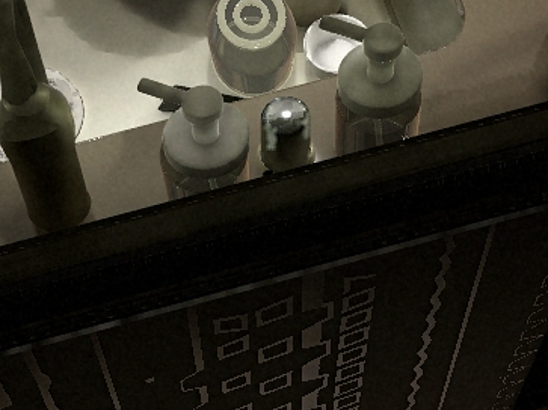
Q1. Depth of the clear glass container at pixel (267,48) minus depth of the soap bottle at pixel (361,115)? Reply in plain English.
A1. Looks like 1.0 feet.

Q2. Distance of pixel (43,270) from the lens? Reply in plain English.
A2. Close to 3.5 feet.

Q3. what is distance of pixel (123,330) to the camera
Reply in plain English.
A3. It's roughly 4.0 feet from the lens.

